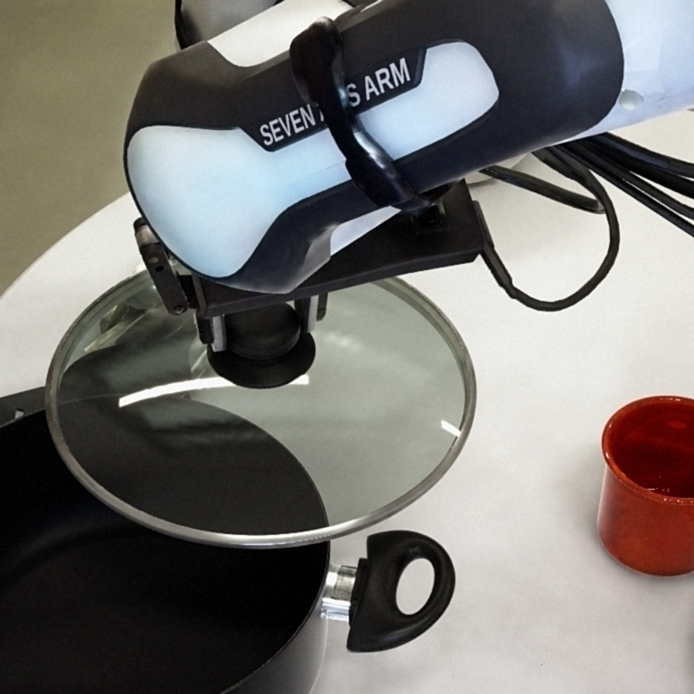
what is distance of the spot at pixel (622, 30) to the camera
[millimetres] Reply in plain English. Relative to the camera, the spot at pixel (622, 30) sits at a depth of 467 mm.
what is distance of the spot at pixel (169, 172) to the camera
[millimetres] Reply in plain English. Relative to the camera, the spot at pixel (169, 172) sits at a depth of 614 mm.
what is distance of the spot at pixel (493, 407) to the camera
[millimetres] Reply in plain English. Relative to the camera, the spot at pixel (493, 407) sits at a depth of 1172 mm.
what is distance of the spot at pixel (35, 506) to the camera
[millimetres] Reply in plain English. Relative to the camera, the spot at pixel (35, 506) sits at a depth of 1063 mm.
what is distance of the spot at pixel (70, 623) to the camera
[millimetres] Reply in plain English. Relative to the camera, the spot at pixel (70, 623) sits at a depth of 1026 mm.
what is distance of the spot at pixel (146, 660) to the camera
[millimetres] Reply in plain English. Relative to the camera, the spot at pixel (146, 660) sits at a depth of 1007 mm.
